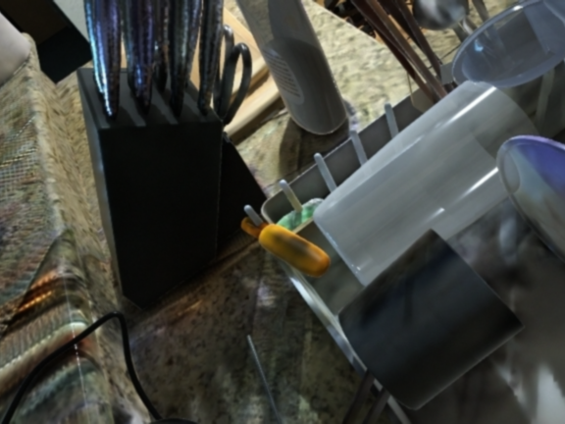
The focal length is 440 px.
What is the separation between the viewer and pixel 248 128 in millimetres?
637

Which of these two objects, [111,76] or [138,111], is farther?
[138,111]

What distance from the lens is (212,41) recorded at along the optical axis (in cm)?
37.5

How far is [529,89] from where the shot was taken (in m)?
0.429

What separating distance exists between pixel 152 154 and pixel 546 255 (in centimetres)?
35.9

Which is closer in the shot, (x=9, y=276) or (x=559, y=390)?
(x=559, y=390)

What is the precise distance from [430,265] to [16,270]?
0.429 metres

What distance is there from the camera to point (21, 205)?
0.545 metres

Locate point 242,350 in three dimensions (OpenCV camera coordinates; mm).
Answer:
(-40, 142, 454)

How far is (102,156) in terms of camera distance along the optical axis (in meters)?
0.388

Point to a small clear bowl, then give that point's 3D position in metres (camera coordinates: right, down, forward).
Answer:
(505, 40), at (0.154, -0.118, 0.297)

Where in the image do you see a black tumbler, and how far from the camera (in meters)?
(393,338), 0.265 meters

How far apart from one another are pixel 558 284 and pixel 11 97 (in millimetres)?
806

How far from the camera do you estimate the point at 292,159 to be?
0.579 metres

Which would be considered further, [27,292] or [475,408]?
[27,292]

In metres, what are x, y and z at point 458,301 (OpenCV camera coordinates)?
(0.103, 0.052, 0.253)

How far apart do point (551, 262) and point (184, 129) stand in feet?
1.119

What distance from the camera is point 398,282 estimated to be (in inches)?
10.90

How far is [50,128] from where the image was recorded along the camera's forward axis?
670 millimetres

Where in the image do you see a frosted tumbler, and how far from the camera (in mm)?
(435, 173), 319 mm
